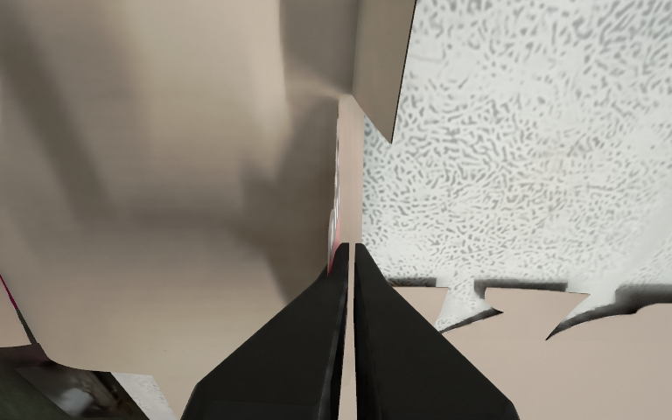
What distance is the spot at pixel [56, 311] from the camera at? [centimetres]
16.5

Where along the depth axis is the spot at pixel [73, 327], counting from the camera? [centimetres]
16.8

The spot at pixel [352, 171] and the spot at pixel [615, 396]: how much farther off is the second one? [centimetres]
12.6

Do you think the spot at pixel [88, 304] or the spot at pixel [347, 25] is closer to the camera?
spot at pixel [347, 25]

